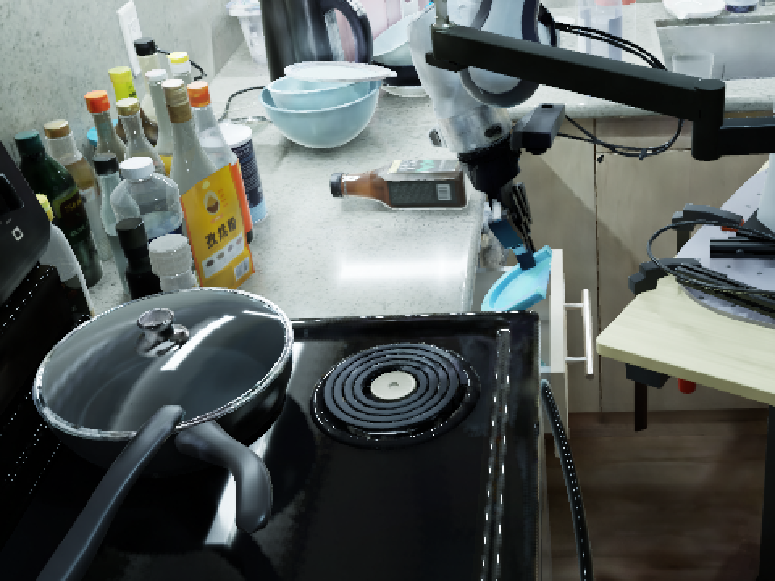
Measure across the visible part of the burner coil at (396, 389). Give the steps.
Physical size ≈ 15.2 cm
Opposite edges: (324, 389), (464, 389)
Size in pixels = 464 − 324 = 140 px
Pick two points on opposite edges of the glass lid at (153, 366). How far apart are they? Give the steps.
Physical size ≈ 26.4 cm
Opposite edges: (37, 405), (290, 321)
Size in pixels = √((290 − 37)² + (405 − 321)²) = 267 px
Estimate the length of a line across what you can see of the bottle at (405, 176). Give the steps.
Physical size ≈ 7.8 cm
Opposite edges: (405, 159), (406, 209)
Size in pixels = √((406 − 405)² + (209 − 159)²) = 50 px
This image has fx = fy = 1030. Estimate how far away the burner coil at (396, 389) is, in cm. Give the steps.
Distance from the camera = focal length × physical size / size in pixels = 1030 × 15.2 / 140 = 111.8 cm
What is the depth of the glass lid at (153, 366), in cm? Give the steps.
Distance from the camera = focal length × physical size / size in pixels = 1030 × 26.4 / 267 = 101.8 cm
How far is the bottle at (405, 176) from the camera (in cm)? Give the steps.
Distance from the camera = focal length × physical size / size in pixels = 1030 × 7.8 / 50 = 160.7 cm
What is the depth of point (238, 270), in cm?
143.9
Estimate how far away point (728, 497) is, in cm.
221.2
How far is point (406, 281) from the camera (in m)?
1.43
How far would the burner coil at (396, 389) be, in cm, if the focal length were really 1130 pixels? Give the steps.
Distance from the camera = focal length × physical size / size in pixels = 1130 × 15.2 / 140 = 122.7 cm
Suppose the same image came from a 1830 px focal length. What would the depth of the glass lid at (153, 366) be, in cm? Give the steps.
Distance from the camera = focal length × physical size / size in pixels = 1830 × 26.4 / 267 = 180.9 cm
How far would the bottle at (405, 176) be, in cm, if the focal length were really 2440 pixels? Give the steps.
Distance from the camera = focal length × physical size / size in pixels = 2440 × 7.8 / 50 = 380.6 cm
